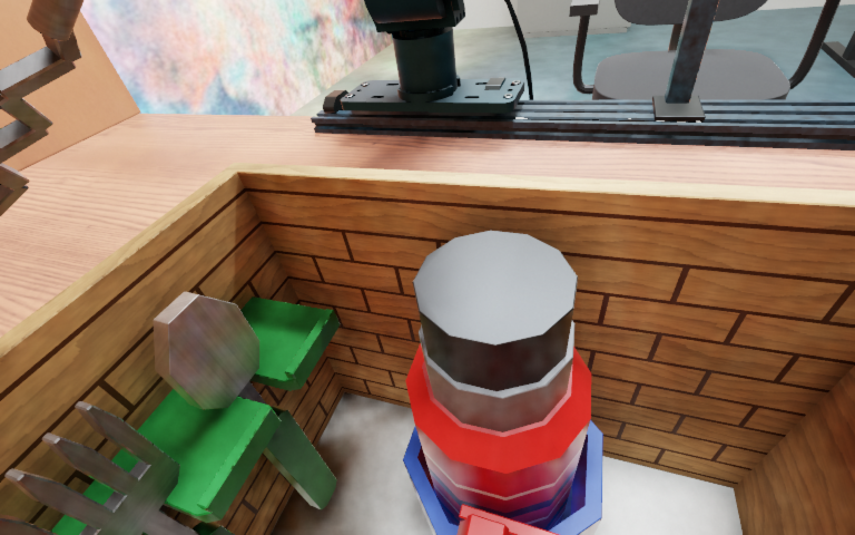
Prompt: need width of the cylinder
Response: 1 inch.

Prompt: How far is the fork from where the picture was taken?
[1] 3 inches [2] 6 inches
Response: 1

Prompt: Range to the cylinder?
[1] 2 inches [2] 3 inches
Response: 2

